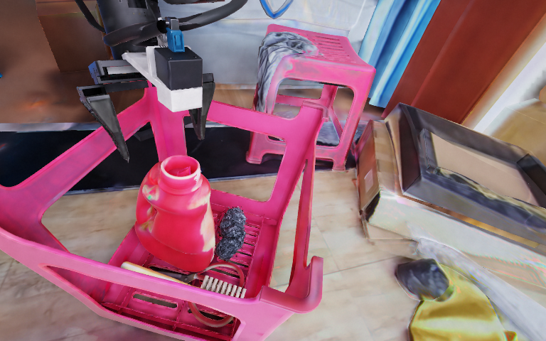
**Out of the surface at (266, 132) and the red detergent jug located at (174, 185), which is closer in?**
That would be the red detergent jug located at (174, 185).

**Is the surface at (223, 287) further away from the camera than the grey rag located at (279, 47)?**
No

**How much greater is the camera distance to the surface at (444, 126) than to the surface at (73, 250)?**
Something like 27 centimetres.

